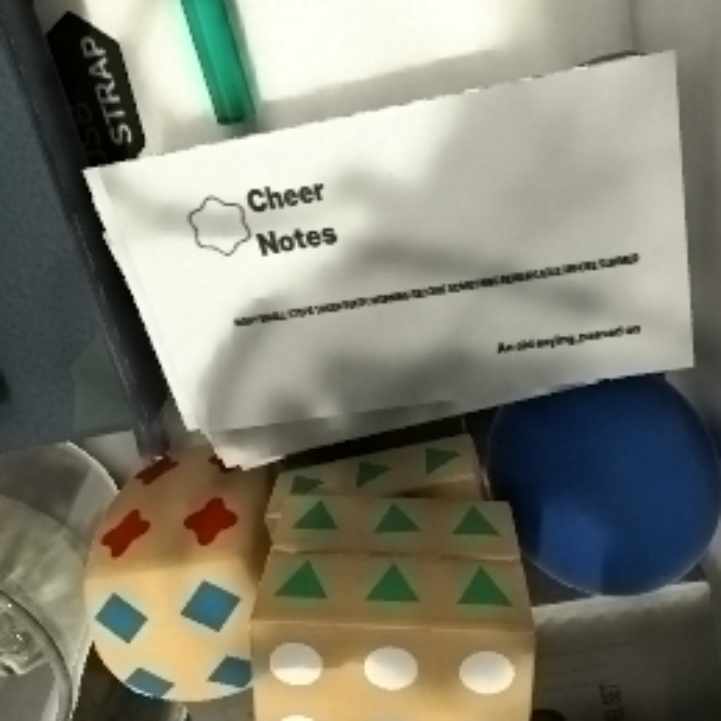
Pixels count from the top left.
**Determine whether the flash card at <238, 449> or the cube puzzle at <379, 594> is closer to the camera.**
The cube puzzle

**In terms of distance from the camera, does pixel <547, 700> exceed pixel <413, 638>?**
Yes

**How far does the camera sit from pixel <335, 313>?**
Approximately 6.2 in

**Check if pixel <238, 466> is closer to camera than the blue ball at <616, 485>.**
No

